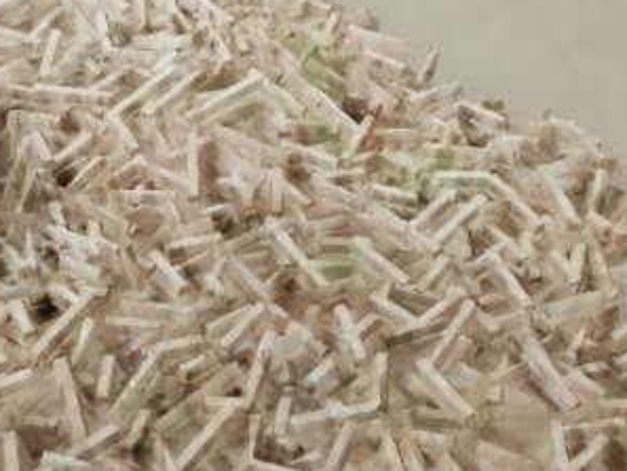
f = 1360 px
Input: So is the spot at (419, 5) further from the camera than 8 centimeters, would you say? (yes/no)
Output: yes
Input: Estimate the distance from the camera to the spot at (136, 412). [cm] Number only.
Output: 11.5
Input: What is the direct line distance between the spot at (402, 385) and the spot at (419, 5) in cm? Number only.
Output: 4.9
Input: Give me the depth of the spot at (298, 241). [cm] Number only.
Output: 13.2
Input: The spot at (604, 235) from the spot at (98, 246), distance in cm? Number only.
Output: 4.7
